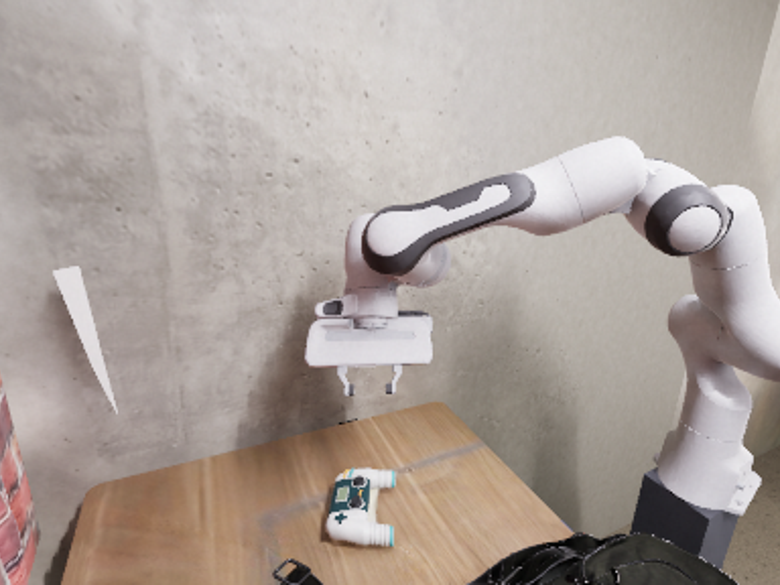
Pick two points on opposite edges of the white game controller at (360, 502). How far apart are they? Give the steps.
Real size: about 13.5 cm
Opposite edges: (359, 544), (361, 469)
Apparent size = sqrt((361 - 359)^2 + (544 - 469)^2) = 75 px
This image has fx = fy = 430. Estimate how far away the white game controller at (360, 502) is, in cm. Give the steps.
Depth = focal length * real size / apparent size = 430 * 13.5 / 75 = 77.4 cm
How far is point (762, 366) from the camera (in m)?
0.729
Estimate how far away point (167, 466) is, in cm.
86.0
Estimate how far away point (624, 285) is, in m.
1.409
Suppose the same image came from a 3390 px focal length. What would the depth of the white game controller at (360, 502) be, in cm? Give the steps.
Depth = focal length * real size / apparent size = 3390 * 13.5 / 75 = 610.2 cm
